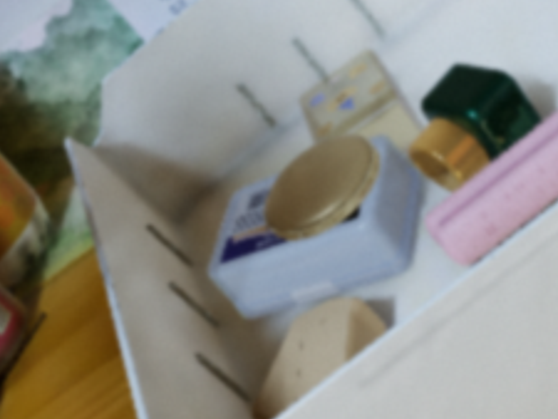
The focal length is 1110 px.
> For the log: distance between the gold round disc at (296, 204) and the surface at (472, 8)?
18.7 centimetres
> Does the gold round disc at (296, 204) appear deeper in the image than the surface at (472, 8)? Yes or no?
no
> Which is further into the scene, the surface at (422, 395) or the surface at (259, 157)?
the surface at (259, 157)
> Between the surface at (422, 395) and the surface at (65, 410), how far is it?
28.6 centimetres
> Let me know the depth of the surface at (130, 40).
73.6 centimetres
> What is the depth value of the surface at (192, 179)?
63.5 centimetres
